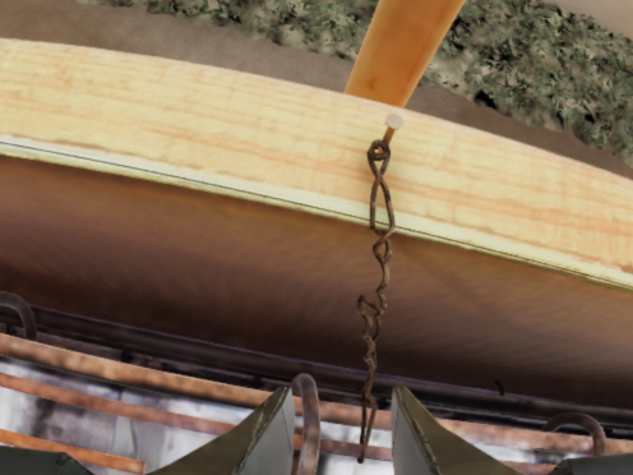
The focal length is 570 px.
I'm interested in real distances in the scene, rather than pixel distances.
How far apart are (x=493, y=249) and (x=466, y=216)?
14 millimetres

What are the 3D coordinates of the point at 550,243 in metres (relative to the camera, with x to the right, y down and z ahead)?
(0.082, 0.001, 0.187)

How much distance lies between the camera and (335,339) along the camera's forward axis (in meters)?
0.430

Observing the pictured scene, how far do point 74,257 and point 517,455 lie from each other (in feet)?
0.937

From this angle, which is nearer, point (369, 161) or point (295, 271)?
point (369, 161)

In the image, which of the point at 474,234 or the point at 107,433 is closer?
the point at 474,234

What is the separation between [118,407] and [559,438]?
21.0 centimetres

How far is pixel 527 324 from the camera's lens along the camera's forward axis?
0.265m

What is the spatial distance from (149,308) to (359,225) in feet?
1.073

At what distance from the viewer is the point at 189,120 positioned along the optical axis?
0.182 m

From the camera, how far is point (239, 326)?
0.461 metres

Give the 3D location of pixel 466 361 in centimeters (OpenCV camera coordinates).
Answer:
(11.9, 9.9, 43.4)

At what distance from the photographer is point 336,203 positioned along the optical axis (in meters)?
0.180

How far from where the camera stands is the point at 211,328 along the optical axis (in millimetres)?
516

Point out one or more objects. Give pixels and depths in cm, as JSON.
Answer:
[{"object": "dark wire tie", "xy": [380, 143], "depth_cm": 17.8}]

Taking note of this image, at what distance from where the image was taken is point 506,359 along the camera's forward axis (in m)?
0.387

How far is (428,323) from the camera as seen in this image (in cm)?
30.6

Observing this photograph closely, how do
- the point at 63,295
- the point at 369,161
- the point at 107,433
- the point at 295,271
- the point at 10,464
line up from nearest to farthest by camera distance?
the point at 10,464
the point at 369,161
the point at 295,271
the point at 107,433
the point at 63,295
